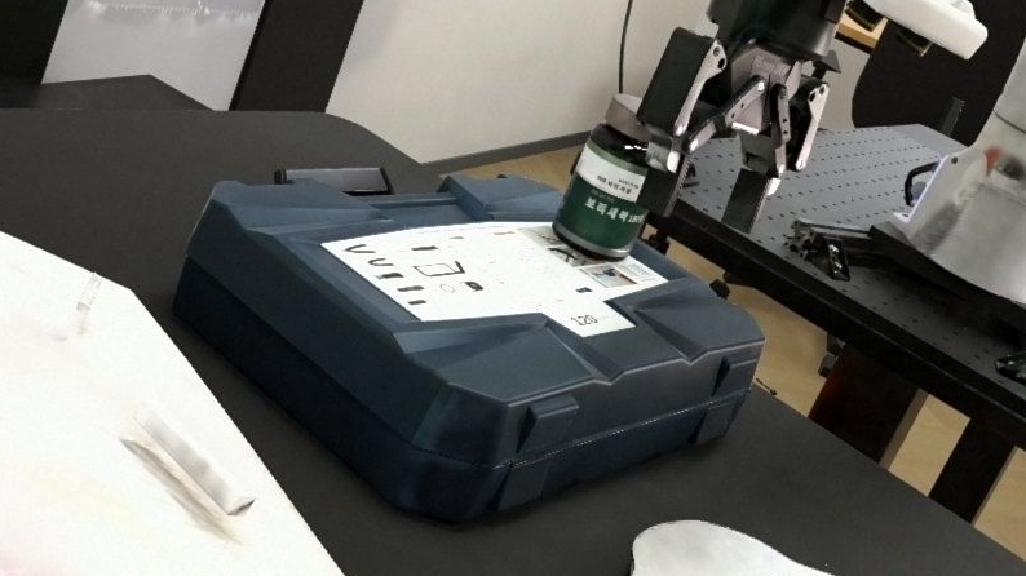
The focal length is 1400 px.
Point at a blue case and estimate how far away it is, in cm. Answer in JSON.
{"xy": [437, 391], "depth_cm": 78.2}
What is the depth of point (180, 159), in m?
1.170
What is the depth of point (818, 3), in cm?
78.7
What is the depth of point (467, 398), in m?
0.782
